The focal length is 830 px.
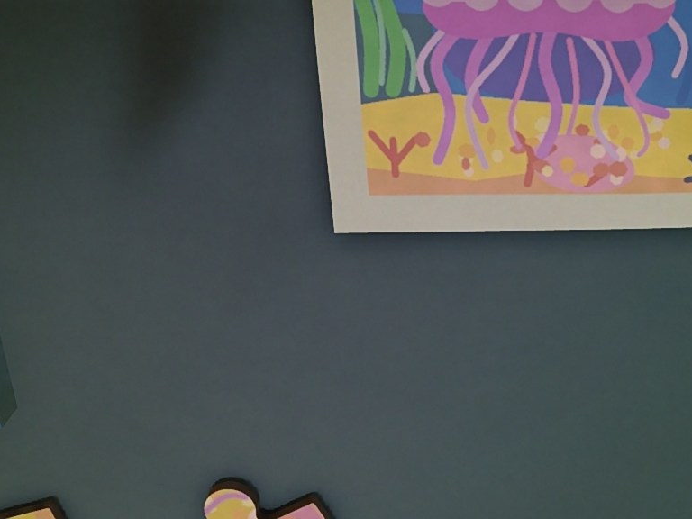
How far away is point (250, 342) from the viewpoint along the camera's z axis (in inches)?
5.81

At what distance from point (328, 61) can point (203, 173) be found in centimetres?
2.8

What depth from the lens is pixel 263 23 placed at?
12.7 cm

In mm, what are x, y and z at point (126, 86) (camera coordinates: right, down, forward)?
(-34, -27, 132)

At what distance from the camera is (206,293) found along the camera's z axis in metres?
0.145

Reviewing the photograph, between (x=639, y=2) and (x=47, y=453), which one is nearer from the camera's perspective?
(x=639, y=2)

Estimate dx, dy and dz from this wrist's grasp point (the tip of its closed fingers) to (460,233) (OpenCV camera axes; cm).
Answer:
(1.5, -0.8, 5.3)

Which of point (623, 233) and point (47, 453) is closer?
point (623, 233)

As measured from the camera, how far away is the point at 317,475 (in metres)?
0.157

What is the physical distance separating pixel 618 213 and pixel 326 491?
0.247 ft

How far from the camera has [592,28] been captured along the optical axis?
122 mm

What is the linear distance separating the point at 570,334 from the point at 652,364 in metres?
0.016

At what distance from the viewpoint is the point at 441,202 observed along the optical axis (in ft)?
0.432

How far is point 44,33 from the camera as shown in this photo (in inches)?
5.12

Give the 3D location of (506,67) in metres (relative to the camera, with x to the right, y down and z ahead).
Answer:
(0.024, -0.029, 0.125)

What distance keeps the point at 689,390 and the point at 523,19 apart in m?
0.073

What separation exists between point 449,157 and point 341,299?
0.032 metres

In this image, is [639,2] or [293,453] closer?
[639,2]

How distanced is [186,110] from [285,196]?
2.1 centimetres

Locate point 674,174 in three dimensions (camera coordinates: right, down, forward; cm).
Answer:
(5.2, -1.3, 12.8)

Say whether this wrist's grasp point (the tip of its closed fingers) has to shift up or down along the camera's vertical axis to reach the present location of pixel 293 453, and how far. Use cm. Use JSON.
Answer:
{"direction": "down", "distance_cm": 3.3}

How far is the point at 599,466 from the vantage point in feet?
0.501

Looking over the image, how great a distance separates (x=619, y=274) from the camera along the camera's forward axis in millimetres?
138

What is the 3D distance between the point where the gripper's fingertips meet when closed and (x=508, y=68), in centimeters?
5.6

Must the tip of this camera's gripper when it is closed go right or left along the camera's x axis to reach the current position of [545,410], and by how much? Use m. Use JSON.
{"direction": "right", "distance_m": 0.032}
